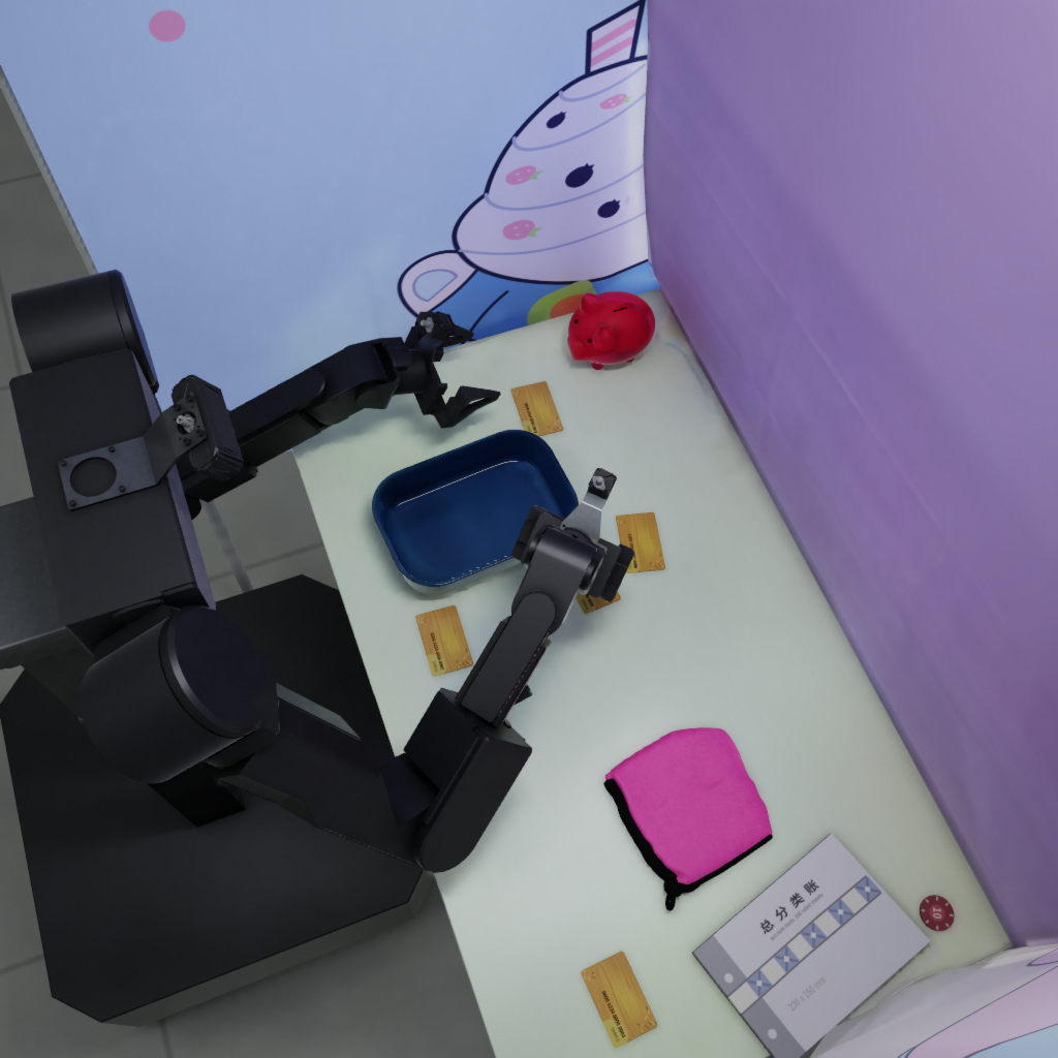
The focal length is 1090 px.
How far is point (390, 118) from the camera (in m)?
1.186
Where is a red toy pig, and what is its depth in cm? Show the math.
Position in the image: (602, 339)
Edge pixels: (568, 330), (654, 330)
Span in the image = 654 - 568 = 86 px
Real span ~ 12.4 cm
Distance = focal length * real span / span in the image = 1090 * 12.4 / 86 = 157.2 cm
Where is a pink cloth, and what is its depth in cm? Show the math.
Position in the image: (671, 815)
Edge pixels: (657, 740), (724, 871)
Span in the image = sqrt((724 - 657)**2 + (871 - 740)**2) = 147 px
Real span ~ 17.1 cm
Distance = focal length * real span / span in the image = 1090 * 17.1 / 147 = 126.8 cm
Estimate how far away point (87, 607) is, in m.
0.908
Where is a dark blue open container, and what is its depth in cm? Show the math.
Position in the image: (450, 517)
Edge pixels: (387, 546), (565, 473)
Span in the image = sqrt((565 - 387)**2 + (546 - 473)**2) = 192 px
Real span ~ 25.6 cm
Distance = focal length * real span / span in the image = 1090 * 25.6 / 192 = 145.3 cm
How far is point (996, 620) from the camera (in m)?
1.001
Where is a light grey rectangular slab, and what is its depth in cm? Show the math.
Position in the image: (815, 914)
Edge pixels: (737, 1012), (880, 885)
Span in the image = sqrt((880 - 737)**2 + (1012 - 885)**2) = 191 px
Real span ~ 22.5 cm
Distance = focal length * real span / span in the image = 1090 * 22.5 / 191 = 128.4 cm
